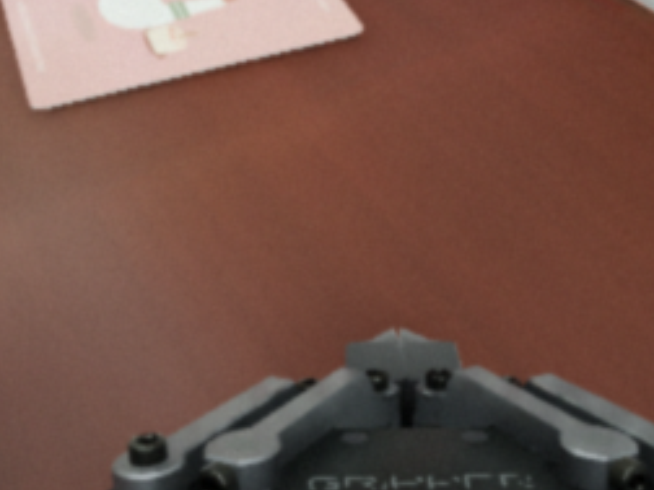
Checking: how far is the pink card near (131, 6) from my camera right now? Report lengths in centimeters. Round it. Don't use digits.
thirty-six centimetres
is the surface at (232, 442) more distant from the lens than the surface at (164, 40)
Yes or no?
no
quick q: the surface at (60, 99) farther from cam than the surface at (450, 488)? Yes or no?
yes
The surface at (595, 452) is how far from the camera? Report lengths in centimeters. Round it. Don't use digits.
twelve centimetres
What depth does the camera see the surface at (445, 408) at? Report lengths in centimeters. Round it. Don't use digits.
sixteen centimetres
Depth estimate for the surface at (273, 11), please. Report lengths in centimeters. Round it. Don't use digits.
thirty-six centimetres
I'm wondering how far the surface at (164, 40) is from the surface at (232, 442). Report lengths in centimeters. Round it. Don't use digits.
twenty-five centimetres
